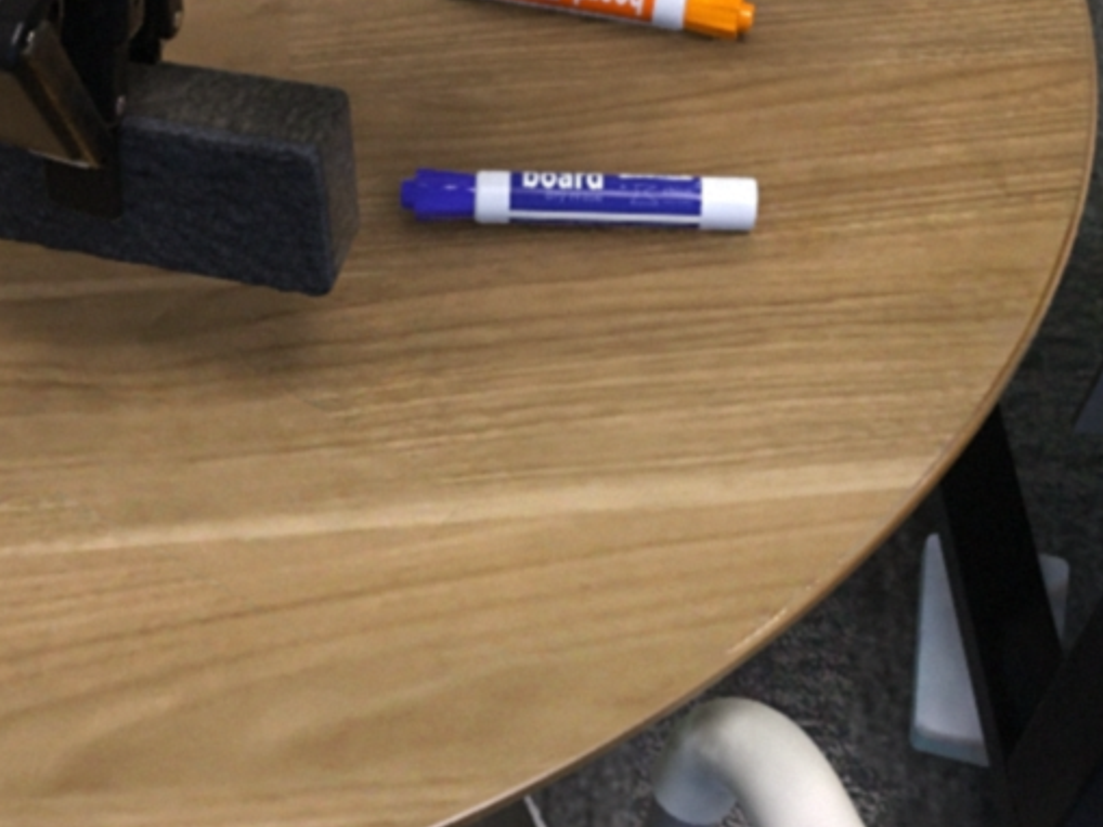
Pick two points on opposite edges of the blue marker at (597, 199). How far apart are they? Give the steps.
Physical size: about 9.5 cm
Edges: (474, 196), (756, 204)
Apparent size = sqrt((756 - 474)^2 + (204 - 196)^2) = 282 px
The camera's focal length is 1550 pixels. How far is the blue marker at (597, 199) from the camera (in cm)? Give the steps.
Depth = focal length * physical size / apparent size = 1550 * 9.5 / 282 = 52.2 cm
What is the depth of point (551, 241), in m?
0.534
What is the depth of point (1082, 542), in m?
1.331
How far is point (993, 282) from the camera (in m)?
0.518
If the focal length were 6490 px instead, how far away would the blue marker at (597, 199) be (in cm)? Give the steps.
Depth = focal length * physical size / apparent size = 6490 * 9.5 / 282 = 218.6 cm
